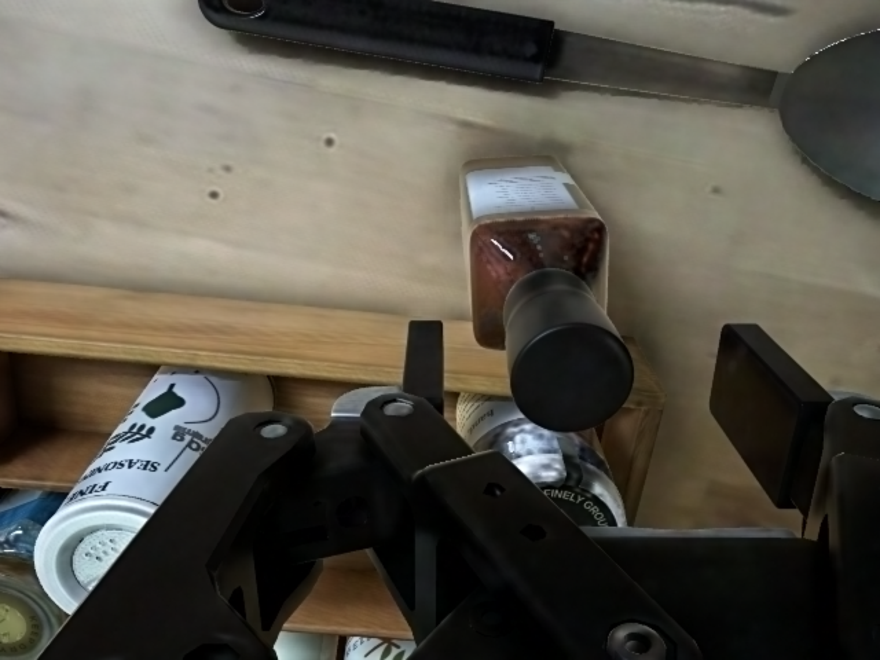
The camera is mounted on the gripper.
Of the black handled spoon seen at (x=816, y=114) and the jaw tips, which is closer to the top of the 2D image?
The black handled spoon seen at (x=816, y=114)

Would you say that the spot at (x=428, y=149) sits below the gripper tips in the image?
No

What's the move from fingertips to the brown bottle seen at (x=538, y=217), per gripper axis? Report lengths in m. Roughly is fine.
0.00 m left, 0.02 m up, 0.05 m forward

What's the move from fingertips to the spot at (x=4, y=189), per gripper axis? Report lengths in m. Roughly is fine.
0.20 m left, 0.01 m up, 0.14 m forward

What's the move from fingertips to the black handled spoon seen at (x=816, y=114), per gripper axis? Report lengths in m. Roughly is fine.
0.11 m right, 0.03 m up, 0.14 m forward

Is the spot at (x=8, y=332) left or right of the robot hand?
Left

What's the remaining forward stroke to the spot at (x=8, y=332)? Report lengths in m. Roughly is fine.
Approx. 0.09 m

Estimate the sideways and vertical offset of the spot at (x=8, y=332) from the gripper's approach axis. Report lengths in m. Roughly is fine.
0.18 m left, 0.03 m down

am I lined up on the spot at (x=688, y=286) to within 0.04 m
No

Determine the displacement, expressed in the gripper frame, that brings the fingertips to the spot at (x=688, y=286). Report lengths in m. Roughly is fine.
0.07 m right, 0.04 m down, 0.14 m forward

